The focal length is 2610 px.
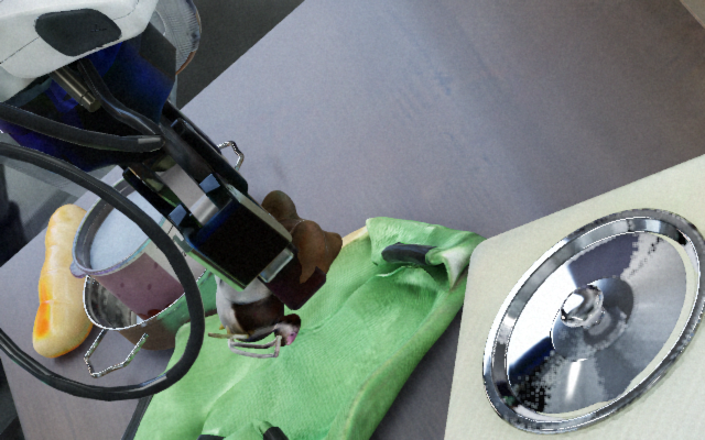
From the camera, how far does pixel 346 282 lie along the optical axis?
4.100 feet

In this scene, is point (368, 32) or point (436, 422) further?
point (368, 32)

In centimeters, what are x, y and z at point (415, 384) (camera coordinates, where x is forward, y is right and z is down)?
(117.6, 2.8, 7.4)

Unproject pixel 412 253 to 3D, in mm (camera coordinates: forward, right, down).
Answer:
(1191, 27, 15)

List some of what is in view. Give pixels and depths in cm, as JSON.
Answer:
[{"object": "silver pot lid", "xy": [610, 284], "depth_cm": 94.9}, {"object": "brown white plush toy", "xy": [240, 310], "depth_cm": 113.9}]

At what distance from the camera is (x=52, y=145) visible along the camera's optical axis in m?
1.058

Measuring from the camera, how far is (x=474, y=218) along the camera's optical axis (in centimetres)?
122.4

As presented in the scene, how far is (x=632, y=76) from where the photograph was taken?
1.214 metres

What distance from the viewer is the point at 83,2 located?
986 mm

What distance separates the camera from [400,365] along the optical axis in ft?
3.821

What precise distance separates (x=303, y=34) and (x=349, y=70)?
0.204 feet

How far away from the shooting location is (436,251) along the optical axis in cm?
117.9

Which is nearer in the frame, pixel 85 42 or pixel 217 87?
pixel 85 42

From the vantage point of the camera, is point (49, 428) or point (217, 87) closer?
point (49, 428)

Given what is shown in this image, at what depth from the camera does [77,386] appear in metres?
0.964

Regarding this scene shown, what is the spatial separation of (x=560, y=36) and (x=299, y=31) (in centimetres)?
20.6

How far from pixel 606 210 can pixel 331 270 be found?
0.303 m

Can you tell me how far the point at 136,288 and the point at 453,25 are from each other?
8.31 inches
